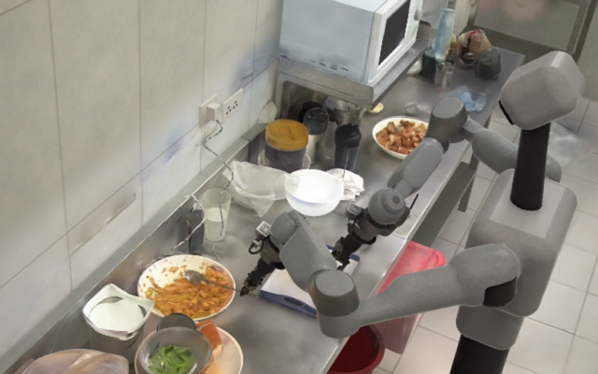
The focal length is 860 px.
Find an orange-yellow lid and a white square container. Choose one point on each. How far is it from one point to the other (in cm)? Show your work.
Orange-yellow lid: pixel (276, 133), depth ~ 274.6 cm
White square container: pixel (106, 316), depth ~ 215.8 cm
Difference across the image ~ 64.2 cm
Depth difference = 274.6 - 215.8 = 58.8 cm
Total distance = sqrt(difference across the image**2 + depth difference**2) = sqrt(64.2**2 + 58.8**2) = 87.1 cm
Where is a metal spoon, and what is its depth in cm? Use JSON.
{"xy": [194, 277], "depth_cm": 238.1}
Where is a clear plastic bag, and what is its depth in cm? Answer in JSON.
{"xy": [285, 185], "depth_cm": 266.3}
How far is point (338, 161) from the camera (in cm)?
288.5
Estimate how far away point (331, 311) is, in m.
1.765
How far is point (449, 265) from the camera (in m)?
1.843
